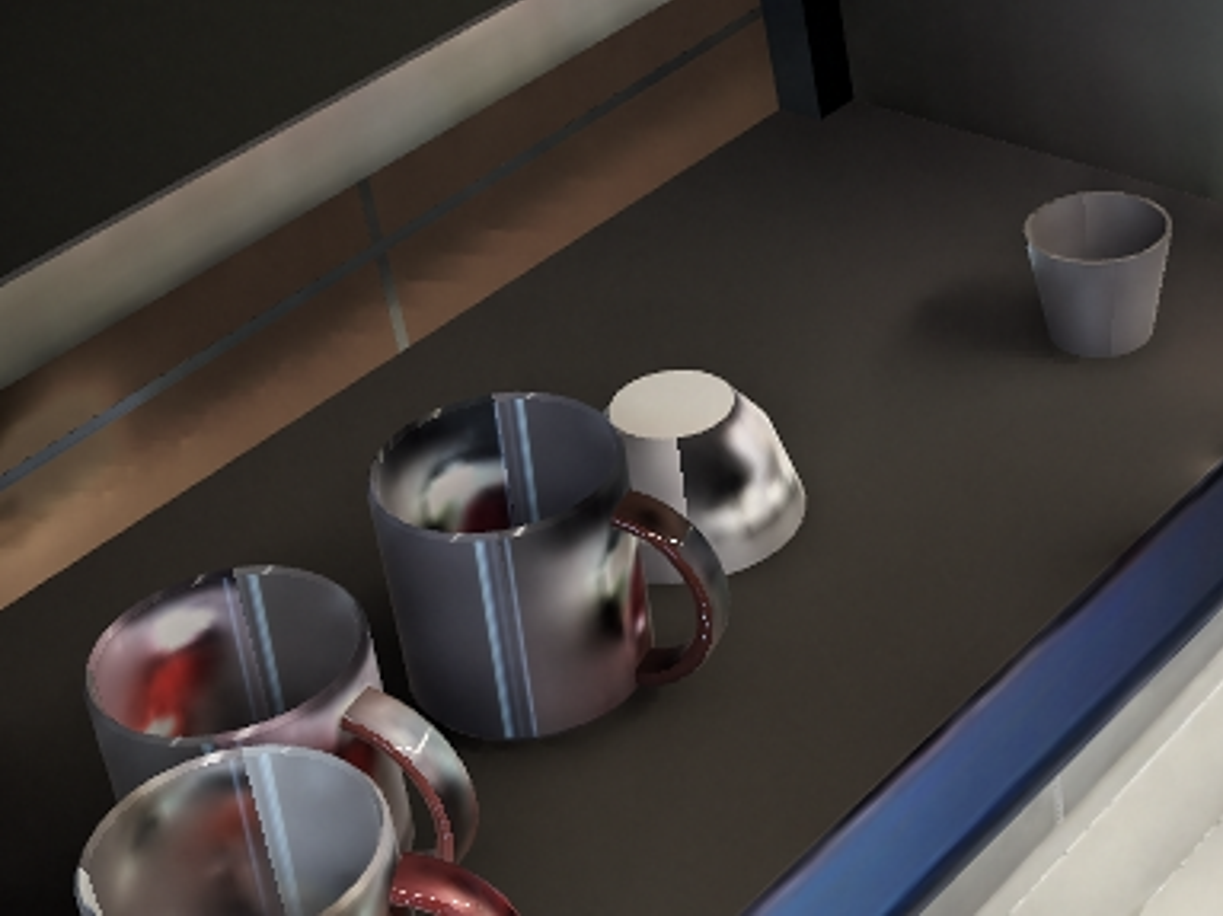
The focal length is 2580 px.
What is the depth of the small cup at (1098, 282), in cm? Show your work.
Actual span: about 6.7 cm
Edge pixels: (1098, 192), (1098, 357)
Span in pixels = 357 - 192 = 165 px
Distance from the camera = focal length * actual span / span in pixels = 2580 * 6.7 / 165 = 104.8 cm
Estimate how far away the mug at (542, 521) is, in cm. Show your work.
Actual span: about 11.1 cm
Edge pixels: (514, 393), (588, 724)
Span in pixels = sqrt((588 - 514)^2 + (724 - 393)^2) = 339 px
Distance from the camera = focal length * actual span / span in pixels = 2580 * 11.1 / 339 = 84.5 cm
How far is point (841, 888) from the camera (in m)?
0.793
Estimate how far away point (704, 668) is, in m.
0.850
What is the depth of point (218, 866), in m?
0.718
